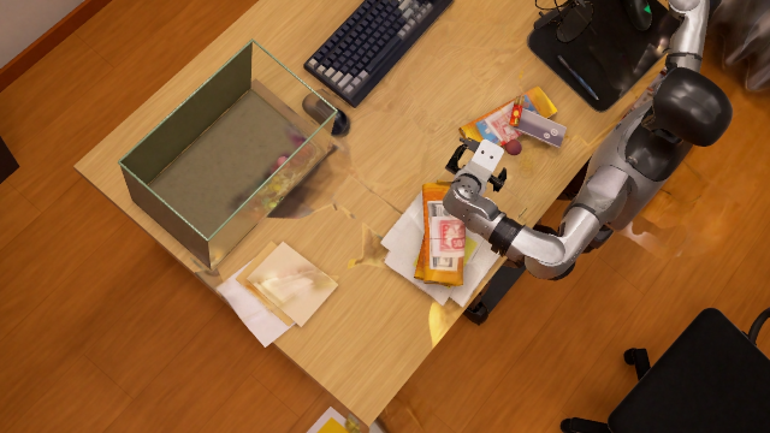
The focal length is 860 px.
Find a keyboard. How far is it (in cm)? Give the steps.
Pixel: (368, 46)
Edge pixels: (353, 12), (402, 56)
Span in the image = sqrt((402 - 353)^2 + (56 - 12)^2) = 66 px
Actual span ≈ 14.8 cm
Distance from the camera = focal length * actual span / span in the image = 860 * 14.8 / 66 = 192.8 cm
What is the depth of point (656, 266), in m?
2.75
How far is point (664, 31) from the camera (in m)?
2.09
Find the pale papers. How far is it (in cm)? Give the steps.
Pixel: (292, 294)
Edge pixels: (242, 321), (310, 263)
Span in the image = sqrt((310 - 242)^2 + (321 - 263)^2) = 89 px
Actual span ≈ 17.9 cm
Distance from the camera = focal length * actual span / span in the image = 860 * 17.9 / 89 = 173.0 cm
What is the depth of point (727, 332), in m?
2.19
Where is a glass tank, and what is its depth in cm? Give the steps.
Pixel: (242, 165)
Edge pixels: (157, 223), (299, 78)
Span in the image = sqrt((299 - 157)^2 + (223 - 78)^2) = 203 px
Actual span ≈ 39.7 cm
Distance from the camera = focal length * actual span / span in the image = 860 * 39.7 / 203 = 168.2 cm
